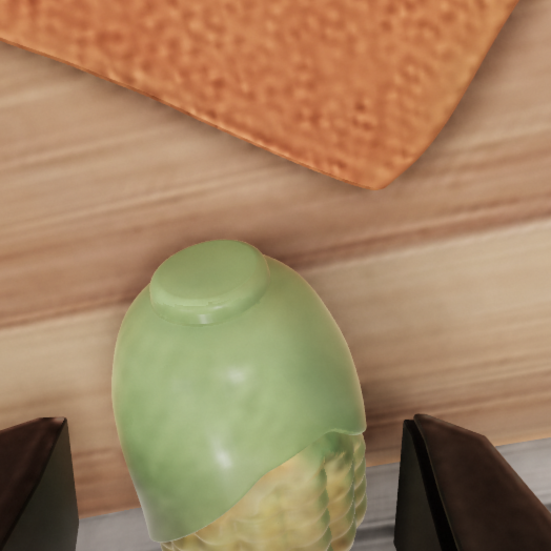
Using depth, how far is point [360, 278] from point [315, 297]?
19 millimeters.
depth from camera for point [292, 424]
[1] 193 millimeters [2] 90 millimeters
2
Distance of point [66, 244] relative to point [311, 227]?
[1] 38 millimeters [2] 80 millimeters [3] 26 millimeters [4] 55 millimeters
1
